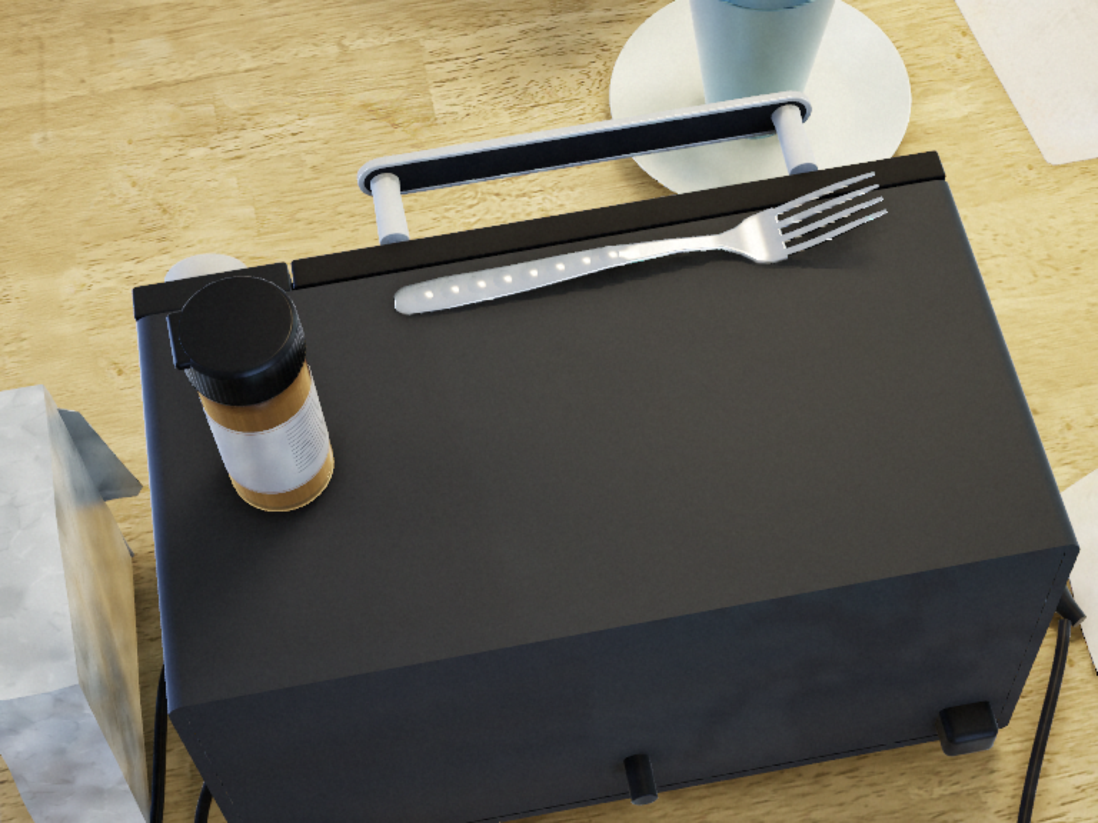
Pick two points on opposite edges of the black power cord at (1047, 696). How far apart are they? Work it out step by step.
Actual span: about 10.3 cm
Edge pixels: (1020, 797), (1074, 600)
Span in pixels = sqrt((1074 - 1020)^2 + (797 - 600)^2) = 204 px
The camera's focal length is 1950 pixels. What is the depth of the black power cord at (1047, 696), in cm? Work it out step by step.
Depth = focal length * actual span / span in pixels = 1950 * 10.3 / 204 = 98.5 cm
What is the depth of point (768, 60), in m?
1.04
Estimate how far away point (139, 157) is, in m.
1.14
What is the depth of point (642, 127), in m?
0.86
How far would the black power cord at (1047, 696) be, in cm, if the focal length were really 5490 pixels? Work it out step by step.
Depth = focal length * actual span / span in pixels = 5490 * 10.3 / 204 = 277.2 cm
